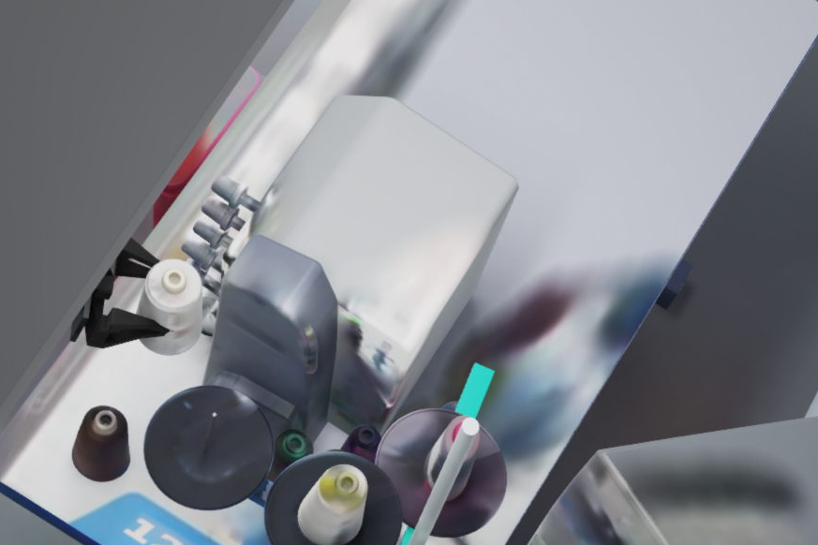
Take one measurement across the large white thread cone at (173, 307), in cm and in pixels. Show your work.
Physical size ≈ 6.9 cm
Opposite edges: (137, 307), (202, 307)
Size in pixels = 202 − 137 = 65 px
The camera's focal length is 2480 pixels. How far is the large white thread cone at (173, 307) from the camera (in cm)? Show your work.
Distance from the camera = focal length × physical size / size in pixels = 2480 × 6.9 / 65 = 263.3 cm
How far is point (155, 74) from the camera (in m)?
1.51
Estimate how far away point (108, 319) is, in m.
2.56
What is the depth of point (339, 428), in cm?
299.2
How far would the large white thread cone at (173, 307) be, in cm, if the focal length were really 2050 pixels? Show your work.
Distance from the camera = focal length × physical size / size in pixels = 2050 × 6.9 / 65 = 217.6 cm
